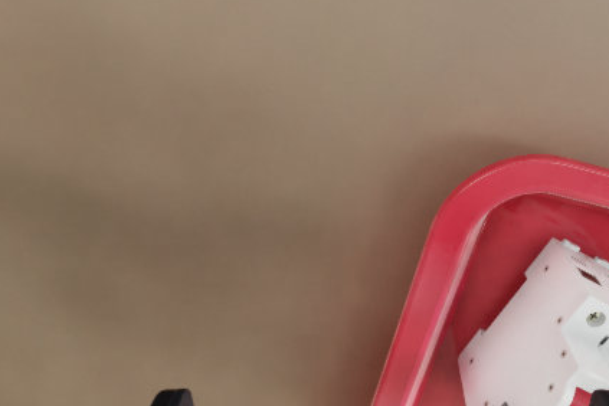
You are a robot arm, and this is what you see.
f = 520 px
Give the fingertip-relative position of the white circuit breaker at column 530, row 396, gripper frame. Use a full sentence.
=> I can touch the white circuit breaker with my fingertips by moving 55 mm right, 47 mm down and 45 mm forward.
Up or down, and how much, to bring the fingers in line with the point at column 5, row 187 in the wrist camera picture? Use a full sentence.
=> Looking through the wrist camera, the vertical separation between the gripper's forward line and the point at column 5, row 187 is 10 mm up.
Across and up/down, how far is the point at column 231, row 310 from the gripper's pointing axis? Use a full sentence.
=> The alignment correction needed for the point at column 231, row 310 in the gripper's frame is 72 mm left and 52 mm down.
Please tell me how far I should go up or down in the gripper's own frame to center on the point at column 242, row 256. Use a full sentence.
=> The up/down offset of the point at column 242, row 256 from the tool axis, in gripper coordinates, is 23 mm down.
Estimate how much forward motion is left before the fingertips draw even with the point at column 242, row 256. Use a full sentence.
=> In the pointing direction, the distance still to close between the jaws and the point at column 242, row 256 is 108 mm.
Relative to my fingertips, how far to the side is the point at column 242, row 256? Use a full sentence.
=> The side offset from the fingertips to the point at column 242, row 256 works out to 62 mm left.
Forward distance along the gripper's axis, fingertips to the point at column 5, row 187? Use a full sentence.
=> Along the tool axis, the point at column 5, row 187 sits beyond the tool tip by 109 mm.
